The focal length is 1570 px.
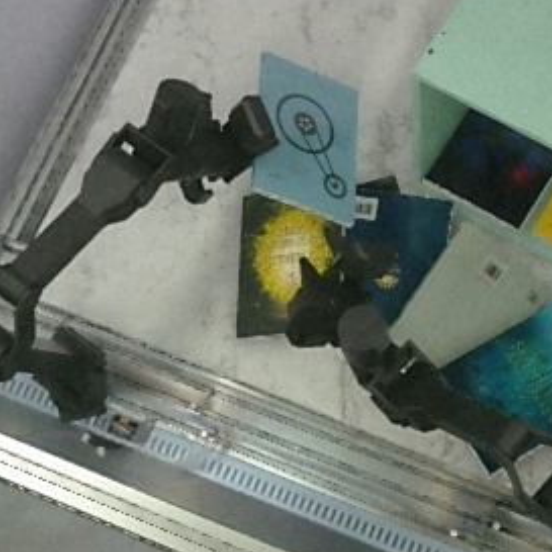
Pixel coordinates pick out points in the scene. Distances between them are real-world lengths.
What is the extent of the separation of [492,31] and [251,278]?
497 millimetres

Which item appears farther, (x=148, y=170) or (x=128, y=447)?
(x=128, y=447)

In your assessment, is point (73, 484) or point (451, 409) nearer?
point (73, 484)

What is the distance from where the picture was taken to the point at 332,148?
6.743 ft

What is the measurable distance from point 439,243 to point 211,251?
0.323m

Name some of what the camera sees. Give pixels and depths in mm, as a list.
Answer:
- light blue book (328,106): 2085 mm

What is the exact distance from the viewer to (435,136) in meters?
2.139

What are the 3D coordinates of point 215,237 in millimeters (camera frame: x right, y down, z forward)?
(-86, -55, 2231)

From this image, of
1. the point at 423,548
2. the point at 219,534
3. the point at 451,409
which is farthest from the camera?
the point at 423,548

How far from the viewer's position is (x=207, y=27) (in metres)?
2.353

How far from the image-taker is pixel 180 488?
2.105 meters

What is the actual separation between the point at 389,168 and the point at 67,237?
0.616 meters

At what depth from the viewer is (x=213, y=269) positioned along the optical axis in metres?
2.214

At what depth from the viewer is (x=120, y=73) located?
2338 millimetres

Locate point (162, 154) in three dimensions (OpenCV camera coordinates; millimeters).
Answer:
(-133, -142, 1838)

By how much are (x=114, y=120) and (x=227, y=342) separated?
390mm

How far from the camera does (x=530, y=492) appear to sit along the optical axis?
2.066 meters

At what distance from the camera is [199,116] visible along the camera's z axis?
193.1 cm
